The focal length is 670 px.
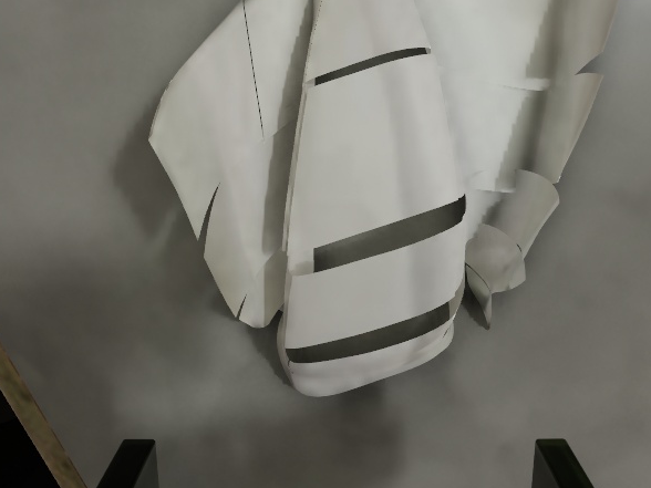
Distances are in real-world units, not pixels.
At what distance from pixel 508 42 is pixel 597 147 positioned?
4.8 centimetres

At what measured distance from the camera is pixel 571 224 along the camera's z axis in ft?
0.75

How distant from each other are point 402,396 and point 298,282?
0.09 meters

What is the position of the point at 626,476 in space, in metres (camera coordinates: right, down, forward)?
(0.114, 0.088, 0.254)

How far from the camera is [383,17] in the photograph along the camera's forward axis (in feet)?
0.59

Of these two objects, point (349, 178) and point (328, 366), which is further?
point (328, 366)

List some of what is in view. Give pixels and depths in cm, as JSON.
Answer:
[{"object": "white tissue", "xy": [517, 141], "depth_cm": 21.3}]

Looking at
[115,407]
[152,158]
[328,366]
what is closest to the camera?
[328,366]

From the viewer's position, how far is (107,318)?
0.24 m

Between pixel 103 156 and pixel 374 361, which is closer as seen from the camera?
pixel 374 361

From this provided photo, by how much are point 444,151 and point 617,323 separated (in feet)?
0.35

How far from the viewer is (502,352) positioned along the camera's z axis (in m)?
0.24

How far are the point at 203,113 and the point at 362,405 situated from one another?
128mm

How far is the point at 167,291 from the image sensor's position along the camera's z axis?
239 mm

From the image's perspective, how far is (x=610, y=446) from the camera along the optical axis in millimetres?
251

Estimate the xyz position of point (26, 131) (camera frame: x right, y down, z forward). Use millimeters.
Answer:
(-100, -38, 225)

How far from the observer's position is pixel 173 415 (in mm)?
252

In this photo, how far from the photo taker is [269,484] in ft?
0.85
